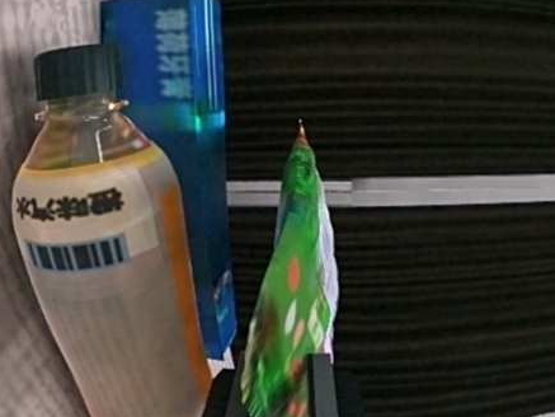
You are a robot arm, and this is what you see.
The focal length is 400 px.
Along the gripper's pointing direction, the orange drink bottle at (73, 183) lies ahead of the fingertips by 1.5 cm.
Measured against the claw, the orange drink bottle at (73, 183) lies left.
